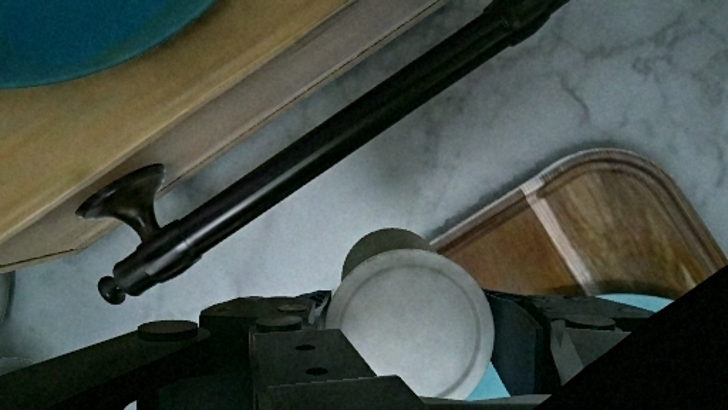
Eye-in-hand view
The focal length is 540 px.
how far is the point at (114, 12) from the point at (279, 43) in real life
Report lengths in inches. 2.7
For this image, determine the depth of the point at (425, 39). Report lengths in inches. 14.5
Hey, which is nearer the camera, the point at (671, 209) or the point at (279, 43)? point at (279, 43)
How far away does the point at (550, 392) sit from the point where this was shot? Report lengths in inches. 4.0
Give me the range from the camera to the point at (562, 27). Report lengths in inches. 14.5
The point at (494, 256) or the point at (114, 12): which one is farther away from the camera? point at (494, 256)
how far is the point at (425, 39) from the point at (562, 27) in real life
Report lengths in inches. 3.7
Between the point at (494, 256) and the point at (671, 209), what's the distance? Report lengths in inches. 4.7
